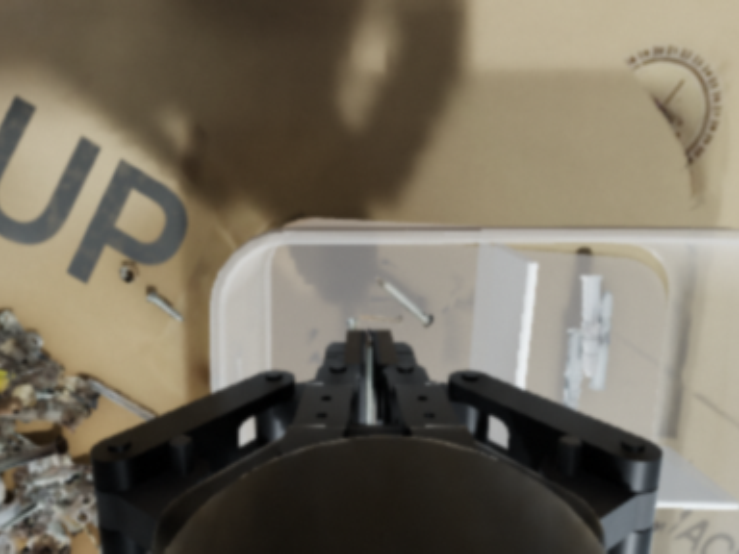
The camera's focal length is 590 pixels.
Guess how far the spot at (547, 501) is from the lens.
Around 7.9 cm

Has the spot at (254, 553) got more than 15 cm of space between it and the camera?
No

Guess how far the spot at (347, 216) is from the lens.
Around 23.4 cm

